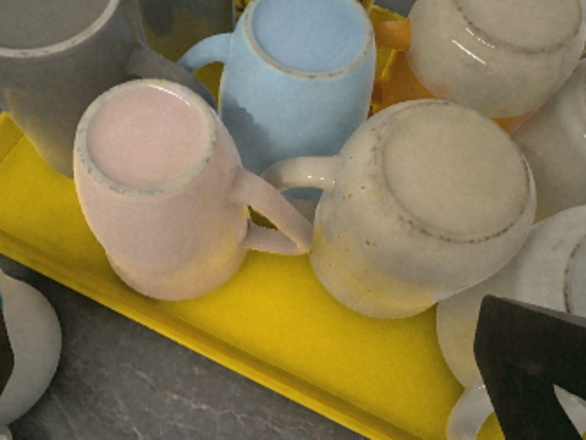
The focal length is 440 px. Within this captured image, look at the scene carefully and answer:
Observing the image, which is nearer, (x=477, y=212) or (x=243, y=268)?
(x=477, y=212)

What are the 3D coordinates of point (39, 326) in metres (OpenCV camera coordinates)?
(-0.125, 0.052, 0.208)

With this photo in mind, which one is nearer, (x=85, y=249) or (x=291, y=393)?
(x=291, y=393)

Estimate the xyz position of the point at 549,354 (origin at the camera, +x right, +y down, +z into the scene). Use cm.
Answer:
(3.7, 2.0, 6.8)

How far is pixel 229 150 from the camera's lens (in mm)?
181

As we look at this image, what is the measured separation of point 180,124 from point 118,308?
0.363 feet

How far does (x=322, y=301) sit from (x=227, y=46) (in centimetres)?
14.5

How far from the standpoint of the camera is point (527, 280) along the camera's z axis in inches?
7.15

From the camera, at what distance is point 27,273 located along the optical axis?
0.797 feet

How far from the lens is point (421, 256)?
178 millimetres

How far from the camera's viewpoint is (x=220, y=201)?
180mm

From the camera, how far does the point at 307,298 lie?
0.26 m

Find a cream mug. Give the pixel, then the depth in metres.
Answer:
(391, 192), 0.180 metres

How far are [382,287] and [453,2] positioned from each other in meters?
0.14

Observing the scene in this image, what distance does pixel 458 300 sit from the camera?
0.769 ft

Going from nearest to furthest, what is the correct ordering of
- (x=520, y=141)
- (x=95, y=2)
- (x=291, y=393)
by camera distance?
1. (x=95, y=2)
2. (x=291, y=393)
3. (x=520, y=141)

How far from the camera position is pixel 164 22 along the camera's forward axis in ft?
0.88

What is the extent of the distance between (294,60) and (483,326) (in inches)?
5.45

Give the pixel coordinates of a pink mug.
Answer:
(136,145)
